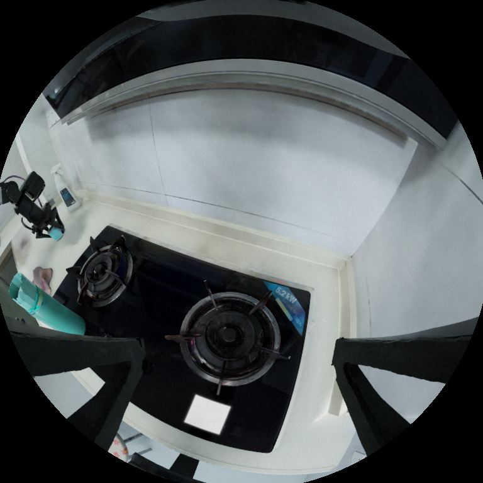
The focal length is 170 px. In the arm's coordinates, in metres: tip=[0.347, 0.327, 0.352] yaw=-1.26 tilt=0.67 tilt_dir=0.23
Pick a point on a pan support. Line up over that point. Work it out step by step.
Pan support: pixel (186, 339)
Spot straight below the gripper: (231, 364)
Offset right in the picture ≈ -0.090 m
Offset up in the picture ≈ 0.044 m
Picture right, in the arm's axes = (cos(yaw), sin(yaw)) = (cos(-1.26), sin(-1.26)) = (0.306, -0.952)
Picture up, in the arm's axes = (-sin(yaw), cos(yaw)) = (0.952, 0.306)
Move = offset right × picture right + offset up × picture up = -0.090 × (0.306, -0.952) + 0.044 × (0.952, 0.306) = (0.014, 0.099) m
Goal = tip + move = (0.347, 0.327) + (0.014, 0.099) = (0.361, 0.426) m
Distance to move = √(0.014² + 0.099²) = 0.100 m
Lined up to begin with (within 0.02 m)? 0.100 ≥ 0.02, so no
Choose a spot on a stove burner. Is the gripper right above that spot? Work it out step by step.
Stove burner: pixel (251, 328)
Spot straight below the gripper: (231, 364)
Offset right in the picture ≈ 0.039 m
Offset up in the picture ≈ 0.076 m
Picture right, in the arm's axes = (cos(yaw), sin(yaw)) = (cos(-1.26), sin(-1.26)) = (0.306, -0.952)
Picture up, in the arm's axes = (-sin(yaw), cos(yaw)) = (0.952, 0.306)
Move = offset right × picture right + offset up × picture up = 0.039 × (0.306, -0.952) + 0.076 × (0.952, 0.306) = (0.084, -0.014) m
Goal = tip + move = (0.347, 0.327) + (0.084, -0.014) = (0.431, 0.313) m
Distance to move = √(0.084² + (-0.014)²) = 0.085 m
Lined up (within 0.02 m)? 0.085 ≥ 0.02, so no
